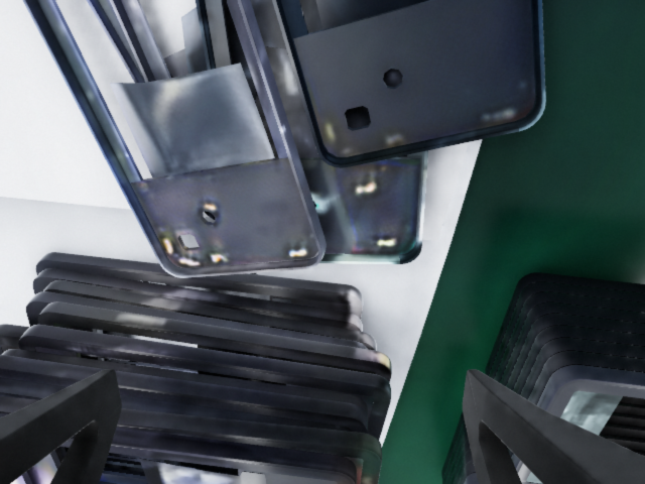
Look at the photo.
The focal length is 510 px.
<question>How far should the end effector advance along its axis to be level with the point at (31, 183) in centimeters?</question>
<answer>11cm from the fingertips.</answer>
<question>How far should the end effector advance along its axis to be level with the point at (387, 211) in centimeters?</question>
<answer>8cm from the fingertips.</answer>
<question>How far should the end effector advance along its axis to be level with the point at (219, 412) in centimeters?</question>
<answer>5cm from the fingertips.</answer>
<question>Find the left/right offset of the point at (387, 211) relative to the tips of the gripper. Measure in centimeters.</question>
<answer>3cm right, roughly.</answer>
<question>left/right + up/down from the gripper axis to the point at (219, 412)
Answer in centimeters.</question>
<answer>Move 3cm left and 5cm down.</answer>
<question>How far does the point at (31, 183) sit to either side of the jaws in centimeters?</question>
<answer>Approximately 12cm left.</answer>
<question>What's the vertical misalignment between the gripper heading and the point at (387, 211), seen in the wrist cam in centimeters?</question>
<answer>The point at (387, 211) is 3cm up.</answer>
